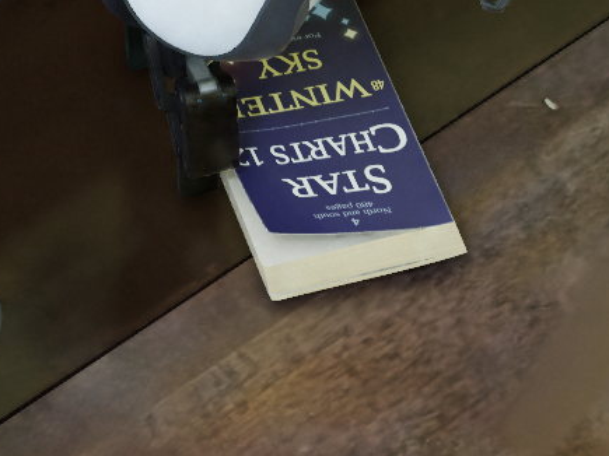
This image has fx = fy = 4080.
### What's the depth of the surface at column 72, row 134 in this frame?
2.15 m.

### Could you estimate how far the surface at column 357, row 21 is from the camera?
2.16 m.

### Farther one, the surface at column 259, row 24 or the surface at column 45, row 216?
The surface at column 45, row 216.

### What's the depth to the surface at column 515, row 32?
2.20 m.

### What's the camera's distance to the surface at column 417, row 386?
2.07 m.

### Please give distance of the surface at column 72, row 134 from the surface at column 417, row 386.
0.24 m.

